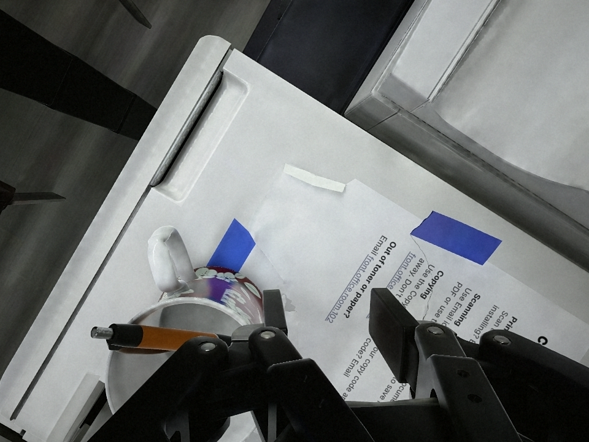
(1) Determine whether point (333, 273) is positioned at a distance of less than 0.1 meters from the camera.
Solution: Nope.
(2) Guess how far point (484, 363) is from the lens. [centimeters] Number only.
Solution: 12.1
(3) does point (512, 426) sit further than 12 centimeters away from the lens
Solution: Nope.
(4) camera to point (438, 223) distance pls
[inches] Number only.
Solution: 12.1
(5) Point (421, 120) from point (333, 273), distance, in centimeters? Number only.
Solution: 12.9
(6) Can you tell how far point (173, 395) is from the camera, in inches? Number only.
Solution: 3.6
